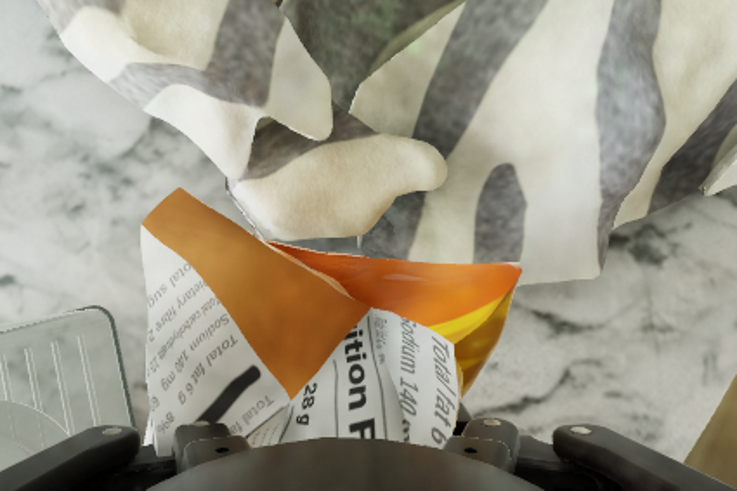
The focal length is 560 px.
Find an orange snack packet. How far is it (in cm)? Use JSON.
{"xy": [352, 344], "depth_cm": 15.0}
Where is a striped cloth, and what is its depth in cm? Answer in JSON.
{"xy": [645, 16], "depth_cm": 18.2}
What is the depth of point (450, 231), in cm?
21.6
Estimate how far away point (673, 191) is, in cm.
21.3
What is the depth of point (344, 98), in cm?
22.5
